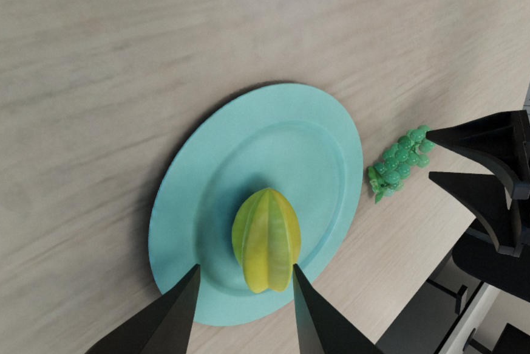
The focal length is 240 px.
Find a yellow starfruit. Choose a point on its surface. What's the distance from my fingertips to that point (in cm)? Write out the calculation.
Where the fingertips would meet: pixel (246, 272), depth ≈ 15.4 cm
Yellow starfruit: pixel (266, 230), depth ≈ 18.3 cm
Ahead = object depth - fingertip depth = 18.3 - 15.4 = 2.9 cm
Right of the fingertips ≈ 1.3 cm
Down from the fingertips ≈ -1.9 cm
Straight-line distance = √(ahead² + right² + down²) = √(2.9² + 1.3² + (-1.9)²) = 3.7 cm
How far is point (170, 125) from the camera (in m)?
0.167
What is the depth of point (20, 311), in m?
0.149
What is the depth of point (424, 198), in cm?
47.4
